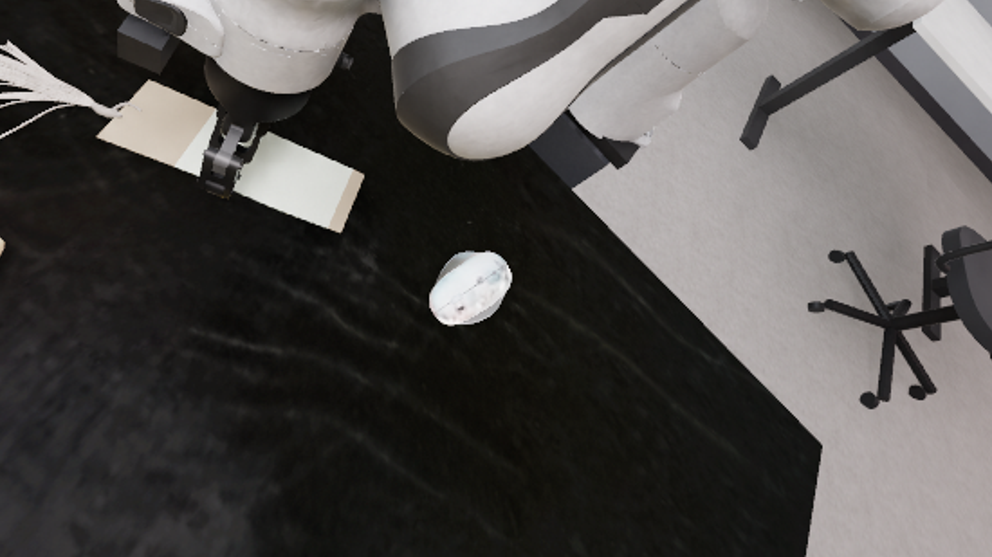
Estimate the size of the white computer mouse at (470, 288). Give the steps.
Real span ~ 6.9 cm
Edges: (440, 274), (499, 303)
Span in the image = sqrt((499 - 440)**2 + (303 - 274)**2) = 66 px
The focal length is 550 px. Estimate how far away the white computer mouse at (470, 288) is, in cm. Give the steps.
Distance = focal length * real span / span in the image = 550 * 6.9 / 66 = 57.5 cm
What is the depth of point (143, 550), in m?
0.37
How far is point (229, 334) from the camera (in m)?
0.45
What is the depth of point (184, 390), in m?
0.41
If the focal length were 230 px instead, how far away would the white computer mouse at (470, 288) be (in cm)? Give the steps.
Distance = focal length * real span / span in the image = 230 * 6.9 / 66 = 24.0 cm
